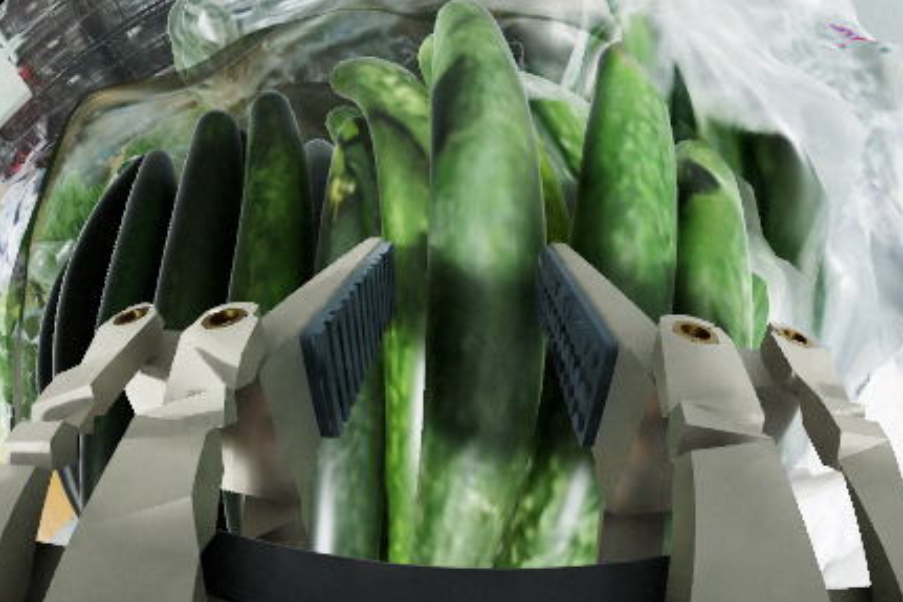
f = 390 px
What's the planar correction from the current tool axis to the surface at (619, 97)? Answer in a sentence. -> It's 5.6 cm right and 5.8 cm up.
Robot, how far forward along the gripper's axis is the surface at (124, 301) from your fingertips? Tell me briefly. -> Around 2.1 cm forward.
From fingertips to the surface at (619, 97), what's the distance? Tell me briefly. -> approx 9.5 cm
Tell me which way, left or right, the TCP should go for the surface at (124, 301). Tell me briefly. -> From what I can see, left.
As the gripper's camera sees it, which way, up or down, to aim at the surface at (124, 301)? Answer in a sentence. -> Go down to aim at the surface at (124, 301).
